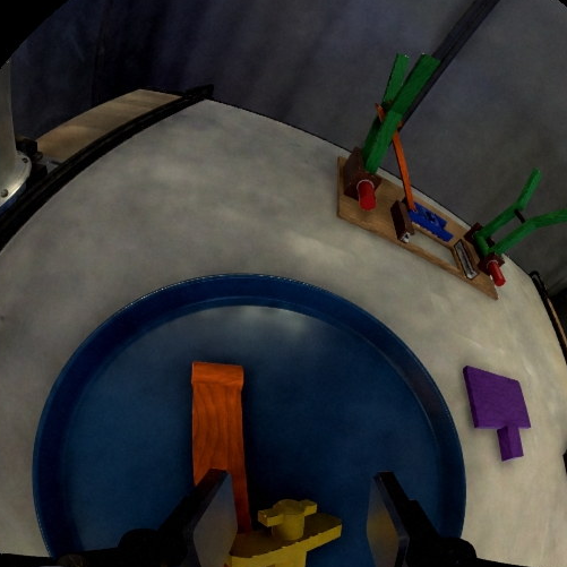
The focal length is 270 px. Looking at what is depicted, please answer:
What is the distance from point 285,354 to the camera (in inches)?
6.36

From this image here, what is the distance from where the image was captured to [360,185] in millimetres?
302

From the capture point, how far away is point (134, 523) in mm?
78

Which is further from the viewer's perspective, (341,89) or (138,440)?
(341,89)

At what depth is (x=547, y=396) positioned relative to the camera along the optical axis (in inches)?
10.11

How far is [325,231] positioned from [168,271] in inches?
6.28

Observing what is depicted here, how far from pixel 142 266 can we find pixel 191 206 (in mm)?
80

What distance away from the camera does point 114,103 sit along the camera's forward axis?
1.135ft

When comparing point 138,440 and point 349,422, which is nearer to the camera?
point 138,440

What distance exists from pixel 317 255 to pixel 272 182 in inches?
4.44

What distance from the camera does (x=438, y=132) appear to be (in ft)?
1.786

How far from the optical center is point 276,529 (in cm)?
8.0

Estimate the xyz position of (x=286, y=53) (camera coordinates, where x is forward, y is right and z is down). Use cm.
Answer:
(47.8, -1.0, -53.3)

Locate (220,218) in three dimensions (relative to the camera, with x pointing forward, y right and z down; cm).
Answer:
(23.3, -5.6, -5.7)

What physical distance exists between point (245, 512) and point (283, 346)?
0.323 ft

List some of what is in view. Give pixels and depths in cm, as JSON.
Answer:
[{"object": "wooden board", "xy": [379, 223], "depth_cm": 31.0}, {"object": "yellow cross-shaped block", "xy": [283, 541], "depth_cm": 7.5}, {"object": "strut", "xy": [400, 152], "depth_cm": 29.5}, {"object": "purple t-shaped board", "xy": [491, 391], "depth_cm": 20.8}]

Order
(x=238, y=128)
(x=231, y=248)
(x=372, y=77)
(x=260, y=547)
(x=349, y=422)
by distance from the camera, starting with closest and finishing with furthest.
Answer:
1. (x=260, y=547)
2. (x=349, y=422)
3. (x=231, y=248)
4. (x=238, y=128)
5. (x=372, y=77)

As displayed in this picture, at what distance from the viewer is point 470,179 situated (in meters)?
0.599
